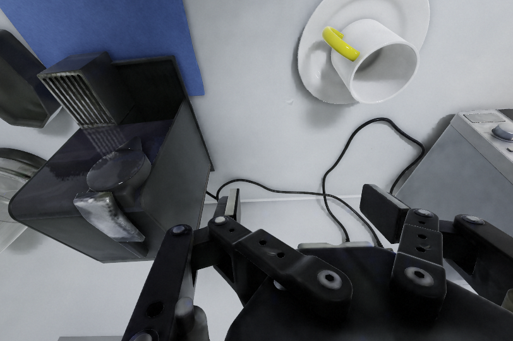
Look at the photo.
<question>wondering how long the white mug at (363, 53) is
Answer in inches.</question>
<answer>4.7 inches</answer>
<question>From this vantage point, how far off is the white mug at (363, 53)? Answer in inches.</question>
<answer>10.1 inches</answer>
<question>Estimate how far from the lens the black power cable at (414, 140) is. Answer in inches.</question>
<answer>18.8 inches</answer>
